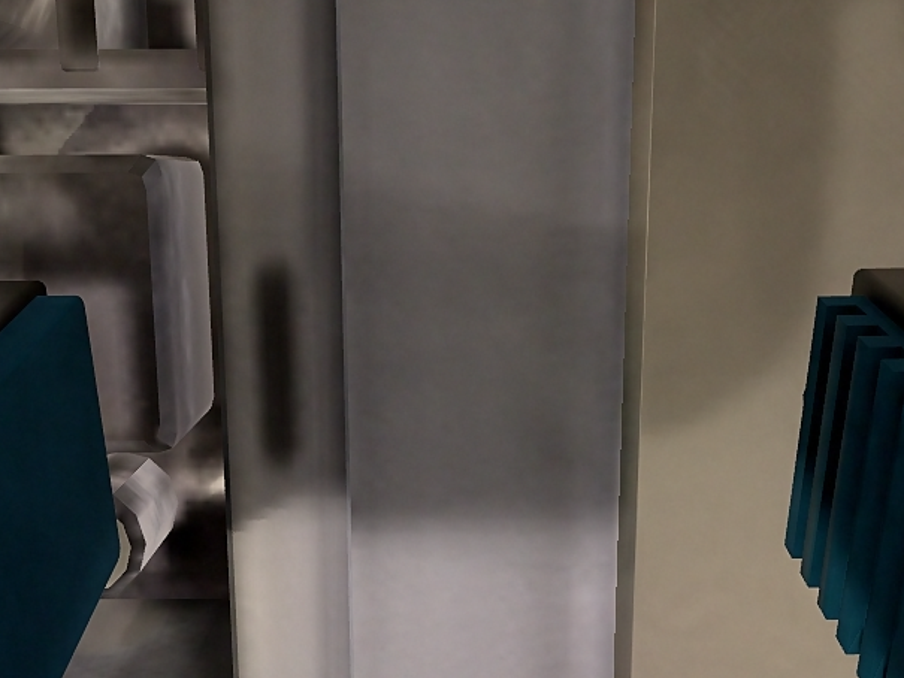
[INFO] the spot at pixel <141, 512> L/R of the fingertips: Left
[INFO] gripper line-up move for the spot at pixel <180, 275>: Left: 0.9 in, up: 0.3 in
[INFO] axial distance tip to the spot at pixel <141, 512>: 0.3 in
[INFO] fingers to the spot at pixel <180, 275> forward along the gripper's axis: 0.5 in
